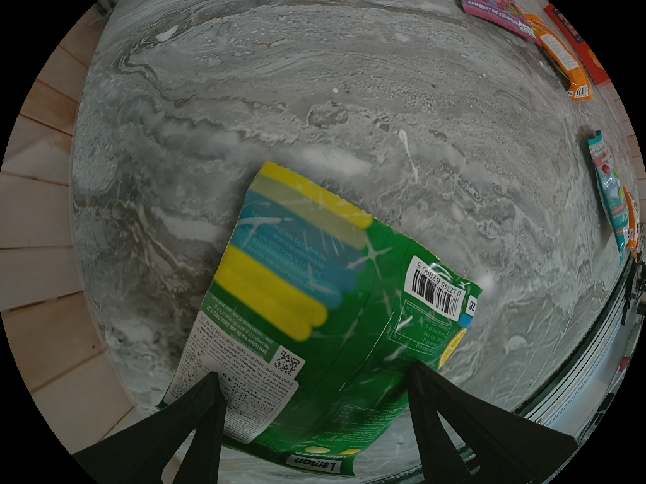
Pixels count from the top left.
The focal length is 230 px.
The distance from the camera to the green snack bag near (373, 307) is 8.0 cm.
From where the picture was taken, pixel (387, 172) is about 10.6 cm away.
Measured from the camera, pixel (542, 124) is 11.4 cm away.
The camera is separated from pixel (431, 259) by 9.1 cm.
Between pixel (330, 311) and pixel (510, 299), the nearer to the camera turns out to be pixel (330, 311).
Pixel (489, 264) lies at roughly 11.1 cm from the camera.
